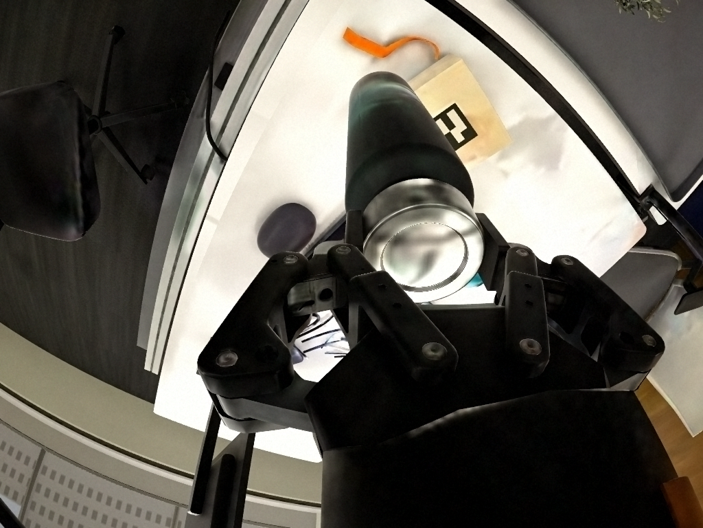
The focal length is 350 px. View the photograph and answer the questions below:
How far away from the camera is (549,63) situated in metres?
0.368

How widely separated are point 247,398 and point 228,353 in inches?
0.47

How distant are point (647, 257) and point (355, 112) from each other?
1266 millimetres

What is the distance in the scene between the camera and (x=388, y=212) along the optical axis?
13.4cm

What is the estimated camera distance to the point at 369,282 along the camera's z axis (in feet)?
0.325

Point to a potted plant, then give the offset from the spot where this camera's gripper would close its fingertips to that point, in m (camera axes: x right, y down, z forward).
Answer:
(625, 3), offset (0.273, -0.270, 0.049)

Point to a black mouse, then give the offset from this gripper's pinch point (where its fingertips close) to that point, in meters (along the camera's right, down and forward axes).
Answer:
(279,228), offset (-0.143, -0.035, 0.358)

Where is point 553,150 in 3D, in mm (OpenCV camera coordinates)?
(319, -178, 463)

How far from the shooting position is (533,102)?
16.43 inches

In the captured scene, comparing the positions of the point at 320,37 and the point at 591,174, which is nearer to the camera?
the point at 320,37

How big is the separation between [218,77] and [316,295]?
0.699 metres

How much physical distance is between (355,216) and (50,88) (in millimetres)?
984

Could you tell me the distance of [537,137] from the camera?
1.480ft

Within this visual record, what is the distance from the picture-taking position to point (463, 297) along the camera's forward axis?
26.57 inches

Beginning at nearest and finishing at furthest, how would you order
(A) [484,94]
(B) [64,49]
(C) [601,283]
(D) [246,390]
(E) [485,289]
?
(D) [246,390] → (C) [601,283] → (A) [484,94] → (E) [485,289] → (B) [64,49]

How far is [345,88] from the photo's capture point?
1.387 feet

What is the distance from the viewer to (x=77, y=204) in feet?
2.572

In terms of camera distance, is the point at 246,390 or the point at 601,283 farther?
the point at 601,283

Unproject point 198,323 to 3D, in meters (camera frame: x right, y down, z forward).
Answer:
(-0.360, 0.139, 0.750)
